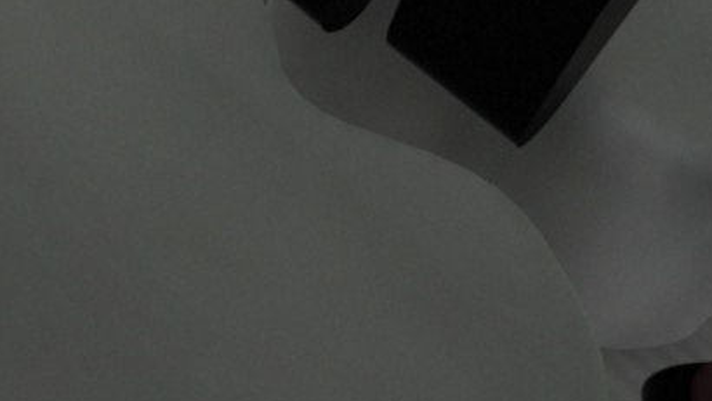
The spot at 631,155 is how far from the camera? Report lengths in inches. I'd estimate 5.4 in.
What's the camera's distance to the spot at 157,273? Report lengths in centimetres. The spot at 157,273 sits about 8.5 cm away.
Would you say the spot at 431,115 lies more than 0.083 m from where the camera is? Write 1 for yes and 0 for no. 1
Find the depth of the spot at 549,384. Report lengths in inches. Estimated at 3.7 in.
